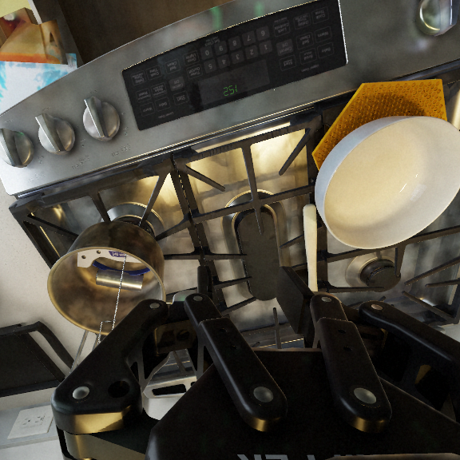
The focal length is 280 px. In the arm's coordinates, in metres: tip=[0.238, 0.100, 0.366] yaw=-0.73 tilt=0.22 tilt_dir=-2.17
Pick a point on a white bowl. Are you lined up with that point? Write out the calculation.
White bowl: at (384, 162)
Going straight down, the gripper lands at: (207, 155)
Gap right in the image ≈ 0.257 m
Gap up in the image ≈ -0.008 m
Image right, in the arm's axes = (cos(yaw), sin(yaw)) = (cos(-0.73), sin(-0.73)) = (0.745, -0.667)
Image up, in the arm's axes = (-sin(yaw), cos(yaw)) = (0.667, 0.745)
Move = gap right × image right + gap up × image up = 0.257 × (0.745, -0.667) + (-0.008) × (0.667, 0.745) = (0.186, -0.177) m
New position = tip + move = (0.238, 0.100) + (0.186, -0.177) = (0.424, -0.077) m
Distance to move = √(0.186² + (-0.177)²) = 0.257 m
Lined up (within 0.02 m)? 0.257 ≥ 0.02, so no
